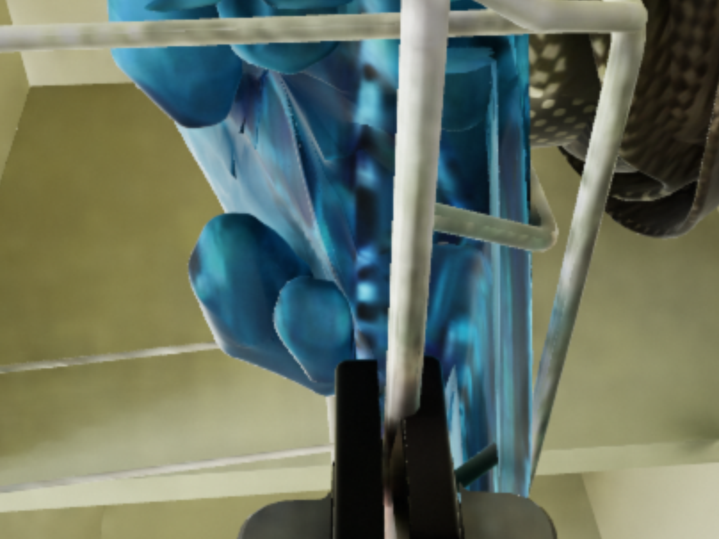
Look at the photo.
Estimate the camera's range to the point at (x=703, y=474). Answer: around 530 mm
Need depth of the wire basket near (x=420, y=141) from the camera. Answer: around 100 mm
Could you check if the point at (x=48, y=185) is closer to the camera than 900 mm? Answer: yep
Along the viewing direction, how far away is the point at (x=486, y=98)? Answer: around 132 mm
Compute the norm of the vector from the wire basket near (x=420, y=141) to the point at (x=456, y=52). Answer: around 34 mm
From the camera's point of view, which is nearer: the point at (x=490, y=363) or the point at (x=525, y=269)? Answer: the point at (x=525, y=269)
